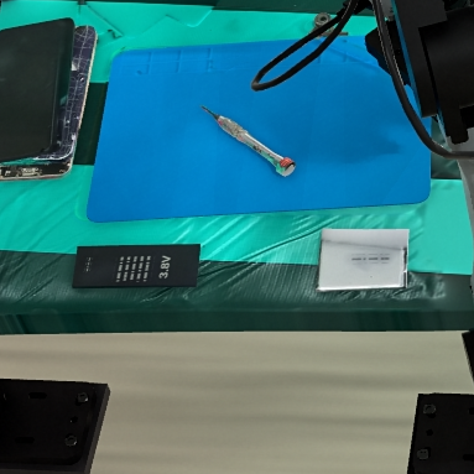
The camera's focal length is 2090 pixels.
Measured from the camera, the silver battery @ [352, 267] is 6 feet away.
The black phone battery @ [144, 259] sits 6 feet from the camera.
